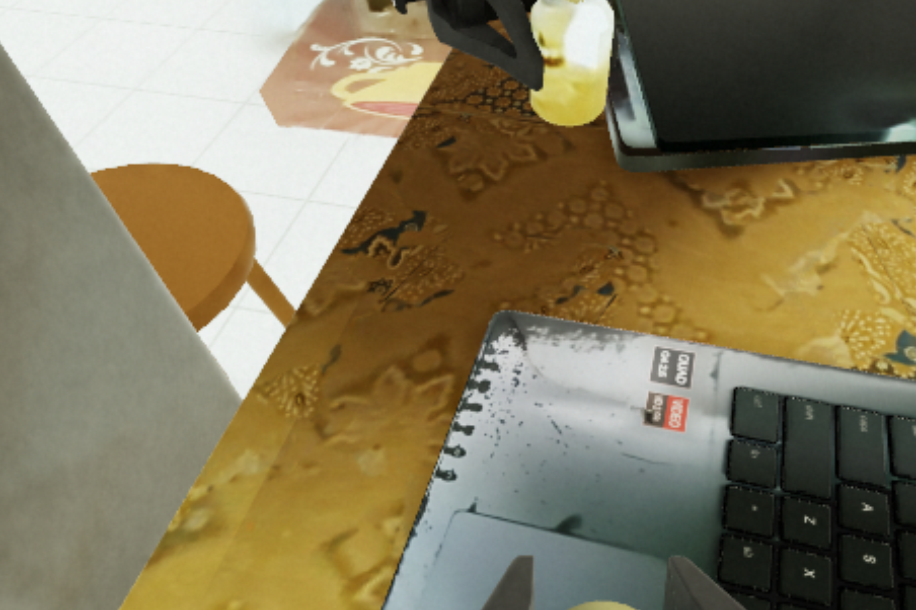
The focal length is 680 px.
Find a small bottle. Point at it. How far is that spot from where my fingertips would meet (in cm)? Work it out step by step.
Where the fingertips would meet: at (599, 585), depth ≈ 11.5 cm
Small bottle: at (576, 67), depth ≈ 26.3 cm
Ahead = object depth − fingertip depth = 26.3 − 11.5 = 14.8 cm
Right of the fingertips ≈ 0.3 cm
Down from the fingertips ≈ -15.2 cm
Distance = √(ahead² + right² + down²) = √(14.8² + 0.3² + (-15.2)²) = 21.2 cm
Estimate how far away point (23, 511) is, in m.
0.213
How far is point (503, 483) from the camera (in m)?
0.233
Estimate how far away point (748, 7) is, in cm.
40.4
